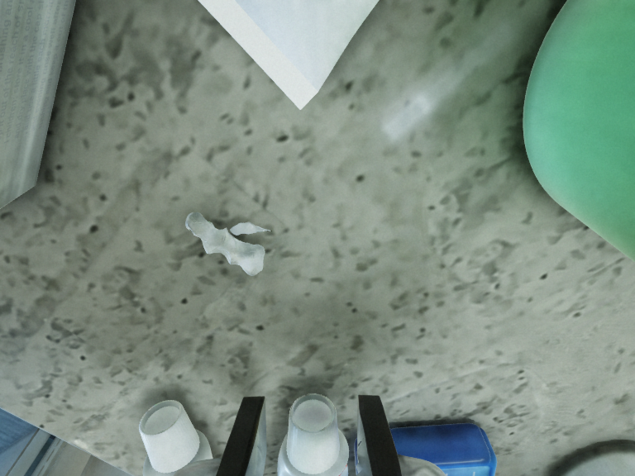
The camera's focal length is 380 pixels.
Give the depth of the small whitish scrap @ x=252, y=261 relative to the camera. I need it in centimeters. Leave out the unit.

11.0

Can you tell how far the spot at x=198, y=164 is from the camera, in centimeters? Leave out the unit.

10.1

Quick check: how far is the spot at x=614, y=128 from the small whitish scrap @ x=252, y=261, in centimeters? Leave out the unit.

8.6

How far away from the viewer does the spot at x=236, y=339 sit, in centimeters? Leave out the unit.

13.0

whats closer to the camera the spot at x=80, y=423 or the spot at x=589, y=235

spot at x=589, y=235

Tell me whether the spot at x=614, y=128 is closer to the camera than the spot at x=200, y=123. Answer yes or no.

Yes.

What depth does the camera see the spot at x=20, y=283 at, in centimeters? Leave out the unit.

11.9

